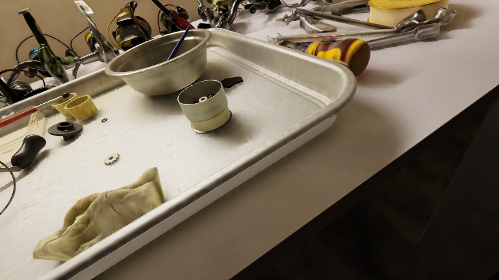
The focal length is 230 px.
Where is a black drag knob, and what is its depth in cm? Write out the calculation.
Location: (63, 129)
Endpoints: (49, 127), (78, 133)
Span in pixels = sqrt((78 - 49)^2 + (133 - 127)^2) = 30 px
Actual span: about 3.1 cm
Distance = focal length * actual span / span in pixels = 230 * 3.1 / 30 = 23.8 cm
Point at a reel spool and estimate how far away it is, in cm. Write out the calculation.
Location: (194, 102)
Endpoints: (184, 114), (227, 100)
Span in pixels = sqrt((227 - 184)^2 + (114 - 100)^2) = 45 px
Actual span: about 3.8 cm
Distance = focal length * actual span / span in pixels = 230 * 3.8 / 45 = 19.4 cm
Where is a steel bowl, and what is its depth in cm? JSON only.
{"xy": [190, 61], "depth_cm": 25.7}
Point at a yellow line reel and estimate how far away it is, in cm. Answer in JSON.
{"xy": [103, 46], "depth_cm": 40.5}
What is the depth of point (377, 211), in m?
0.835
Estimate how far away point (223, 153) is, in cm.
17.6
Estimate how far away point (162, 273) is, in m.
0.120
